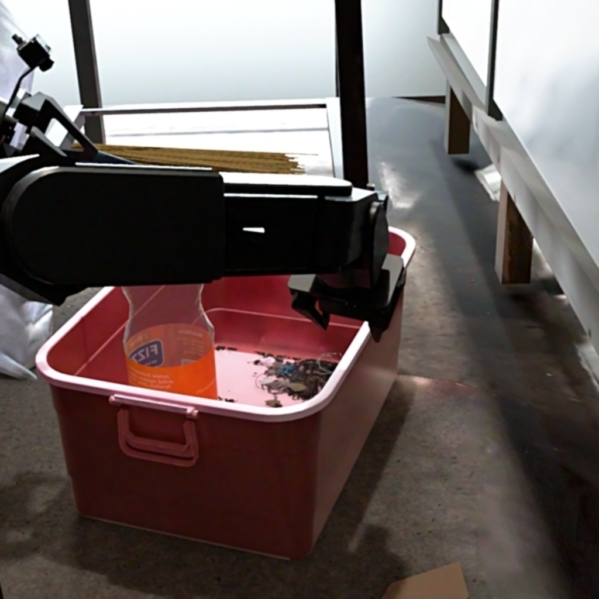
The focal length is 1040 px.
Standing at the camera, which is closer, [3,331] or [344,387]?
[344,387]

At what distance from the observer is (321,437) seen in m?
1.09

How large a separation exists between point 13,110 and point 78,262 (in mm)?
402

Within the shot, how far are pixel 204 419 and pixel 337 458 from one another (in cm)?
18.9

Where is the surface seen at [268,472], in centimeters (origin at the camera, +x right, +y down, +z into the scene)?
(-3.2, 18.1, 108.2)

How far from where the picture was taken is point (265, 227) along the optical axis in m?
0.83

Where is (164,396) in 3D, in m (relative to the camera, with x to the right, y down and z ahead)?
(-0.137, 0.099, 1.059)

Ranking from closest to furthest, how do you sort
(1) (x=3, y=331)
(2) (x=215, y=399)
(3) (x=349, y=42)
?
(2) (x=215, y=399) → (1) (x=3, y=331) → (3) (x=349, y=42)

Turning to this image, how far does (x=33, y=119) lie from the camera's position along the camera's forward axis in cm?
108.0

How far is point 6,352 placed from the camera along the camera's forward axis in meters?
1.53

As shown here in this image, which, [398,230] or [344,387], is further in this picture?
[398,230]

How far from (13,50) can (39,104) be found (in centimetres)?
34.4

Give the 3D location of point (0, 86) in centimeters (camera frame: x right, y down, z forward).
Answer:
(-40.3, -28.7, 140.0)

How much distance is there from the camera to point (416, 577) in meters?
1.12

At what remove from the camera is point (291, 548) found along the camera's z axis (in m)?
1.14

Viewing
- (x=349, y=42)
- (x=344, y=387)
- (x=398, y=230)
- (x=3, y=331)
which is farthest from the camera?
(x=349, y=42)

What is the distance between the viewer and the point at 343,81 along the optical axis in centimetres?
165.8

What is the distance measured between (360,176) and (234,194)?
0.93 m

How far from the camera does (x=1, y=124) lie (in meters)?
1.03

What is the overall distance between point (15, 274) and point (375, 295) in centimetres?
39.4

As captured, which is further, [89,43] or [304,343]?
[89,43]

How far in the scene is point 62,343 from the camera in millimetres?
1181

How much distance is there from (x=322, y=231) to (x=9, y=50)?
2.357 feet
